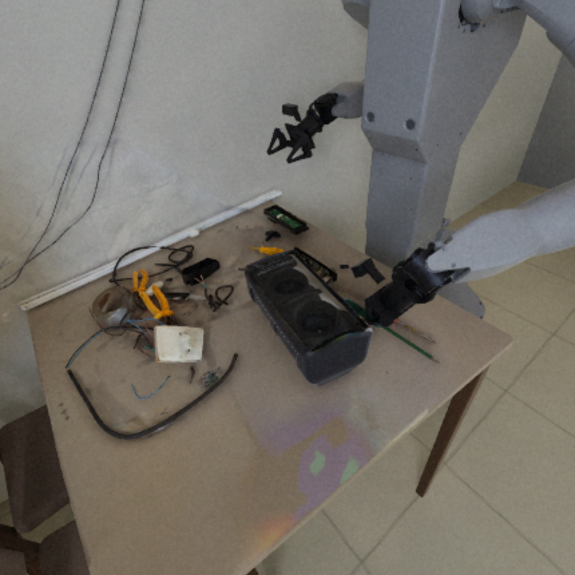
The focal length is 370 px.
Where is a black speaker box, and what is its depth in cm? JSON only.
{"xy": [353, 348], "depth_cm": 68.0}
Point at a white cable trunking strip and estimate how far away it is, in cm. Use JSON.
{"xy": [87, 278], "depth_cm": 108.7}
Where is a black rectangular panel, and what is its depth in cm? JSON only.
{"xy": [294, 292], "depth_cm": 76.4}
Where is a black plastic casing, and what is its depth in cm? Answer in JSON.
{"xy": [211, 265], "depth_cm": 104.6}
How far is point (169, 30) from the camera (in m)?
0.954
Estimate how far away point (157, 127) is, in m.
1.046
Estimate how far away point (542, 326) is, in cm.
176.8
